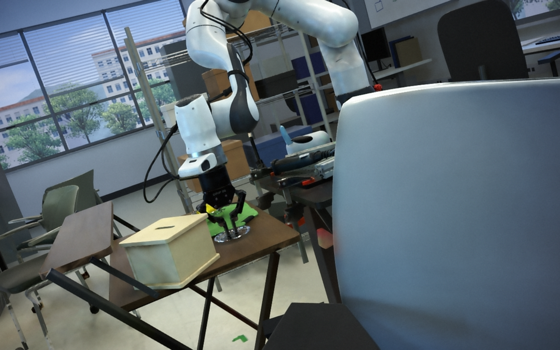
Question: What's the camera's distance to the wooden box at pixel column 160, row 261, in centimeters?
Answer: 106.6 cm.

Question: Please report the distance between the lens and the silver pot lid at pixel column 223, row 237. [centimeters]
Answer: 127.9 cm.

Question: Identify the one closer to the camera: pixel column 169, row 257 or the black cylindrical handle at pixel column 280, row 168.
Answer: Pixel column 169, row 257.

